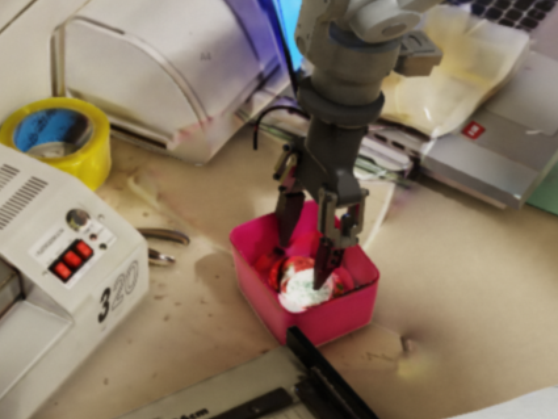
<question>is the camera less than 20 ft away from the round disc @ (277, 273)
Yes or no?</question>
<answer>yes</answer>
<question>If I'm looking through this camera, how far away is the point at (486, 259)?</question>
<answer>8.3 ft</answer>
<question>How far is the point at (1, 306) from me, looking through this camera?</question>
<answer>7.7 ft</answer>
<question>What's the range from the camera to the point at (236, 71)?</question>
<answer>8.6 ft</answer>
<question>How far off is the point at (47, 225) from whoever took this picture?</question>
<answer>7.8 ft</answer>
